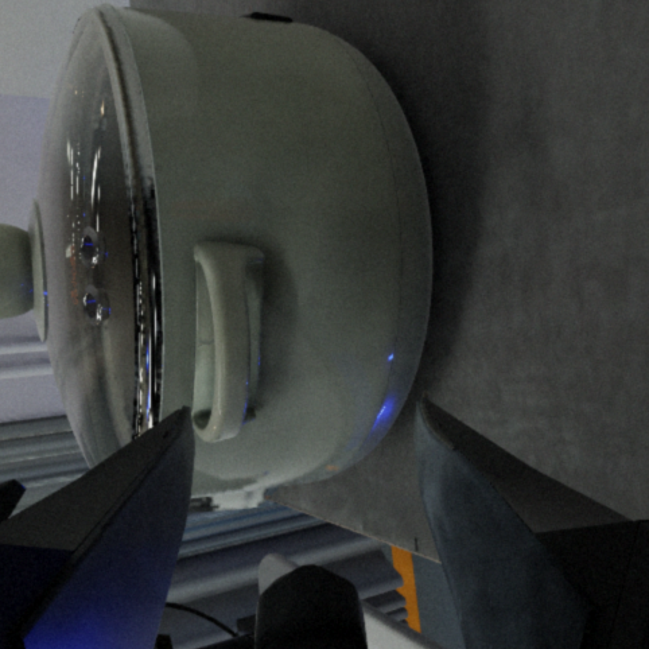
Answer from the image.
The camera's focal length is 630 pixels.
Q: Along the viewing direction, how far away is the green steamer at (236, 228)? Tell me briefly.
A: 8.9 in.
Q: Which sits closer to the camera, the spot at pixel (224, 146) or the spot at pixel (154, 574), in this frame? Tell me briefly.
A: Pretty sure it's the spot at pixel (154, 574).
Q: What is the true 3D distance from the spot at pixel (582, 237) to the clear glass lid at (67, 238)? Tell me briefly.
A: The distance is about 7.6 in.
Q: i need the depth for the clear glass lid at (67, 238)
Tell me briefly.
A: The clear glass lid at (67, 238) sits about 9.9 in away.
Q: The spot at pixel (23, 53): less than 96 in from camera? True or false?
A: true
